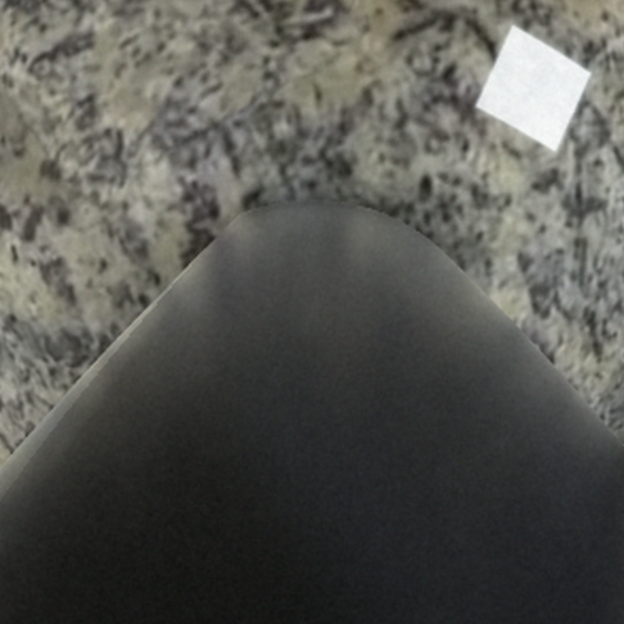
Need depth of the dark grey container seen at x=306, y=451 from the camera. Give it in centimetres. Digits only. 3.6
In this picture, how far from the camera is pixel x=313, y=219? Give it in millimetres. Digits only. 124
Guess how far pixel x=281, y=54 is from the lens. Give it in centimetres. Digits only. 14.4
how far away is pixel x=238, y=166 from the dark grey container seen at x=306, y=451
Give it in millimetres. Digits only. 135
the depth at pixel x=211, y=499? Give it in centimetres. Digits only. 3.1
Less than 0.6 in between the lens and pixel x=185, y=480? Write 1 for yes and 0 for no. 0
